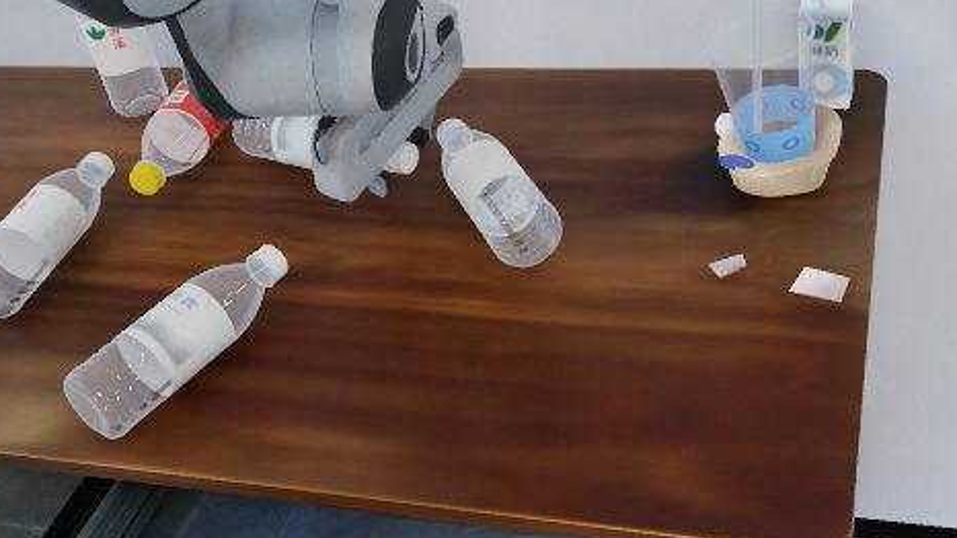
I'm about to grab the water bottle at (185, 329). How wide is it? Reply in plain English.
Measured across, the water bottle at (185, 329) comes to 6.1 cm.
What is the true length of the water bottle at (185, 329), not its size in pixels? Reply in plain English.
Measured end to end, the water bottle at (185, 329) is approximately 19.3 cm.
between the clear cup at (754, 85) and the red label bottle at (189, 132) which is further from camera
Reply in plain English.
Seen from the camera, of the clear cup at (754, 85) and the red label bottle at (189, 132) the further one is the red label bottle.
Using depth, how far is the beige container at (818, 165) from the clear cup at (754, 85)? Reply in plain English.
Going straight from the beige container at (818, 165) to the clear cup at (754, 85) covers 9.5 cm.
